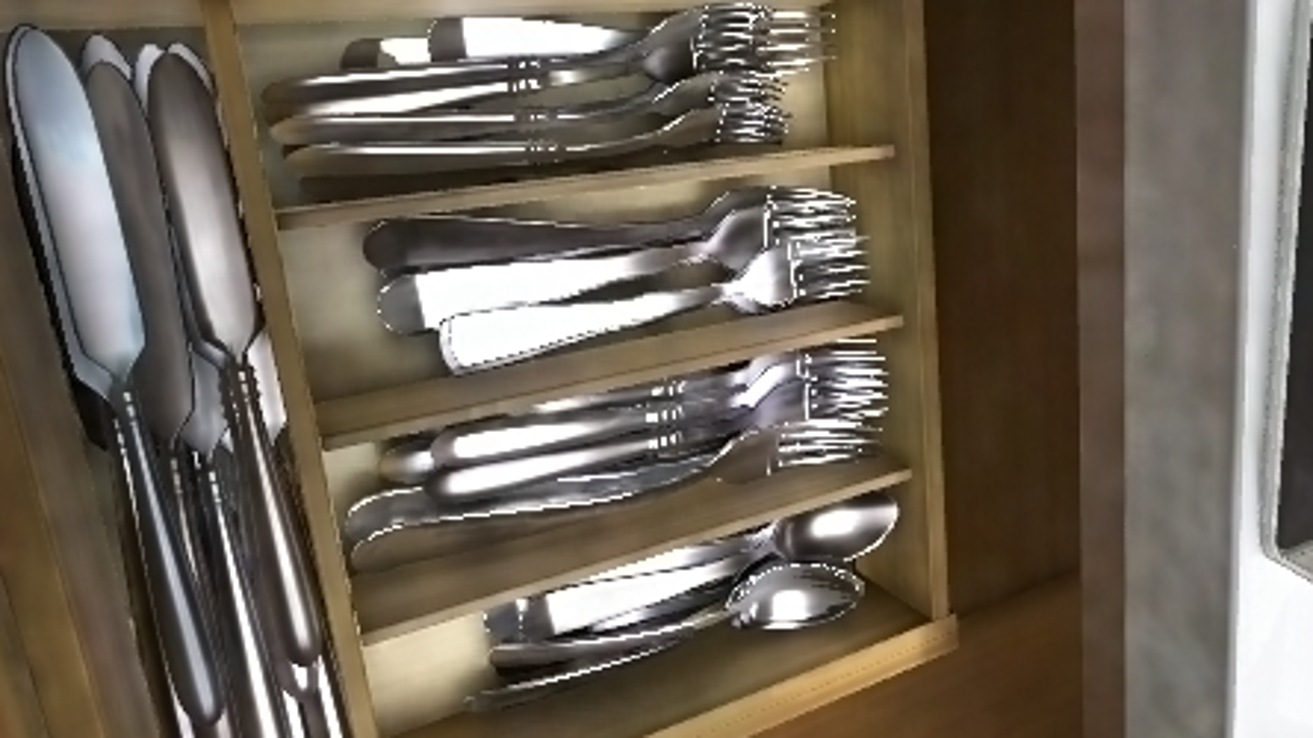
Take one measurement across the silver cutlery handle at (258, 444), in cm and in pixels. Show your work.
Actual size ≈ 19.9 cm
Edges: (167, 53), (311, 666)
Size in pixels = sqrt((311 - 167)^2 + (666 - 53)^2) = 630 px
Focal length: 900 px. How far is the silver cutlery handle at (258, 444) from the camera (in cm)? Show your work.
Distance = focal length * actual size / size in pixels = 900 * 19.9 / 630 = 28.4 cm
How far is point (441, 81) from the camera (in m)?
0.30
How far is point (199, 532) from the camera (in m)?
0.29
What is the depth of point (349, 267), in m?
0.31
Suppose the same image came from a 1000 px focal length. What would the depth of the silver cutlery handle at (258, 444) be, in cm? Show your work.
Distance = focal length * actual size / size in pixels = 1000 * 19.9 / 630 = 31.6 cm
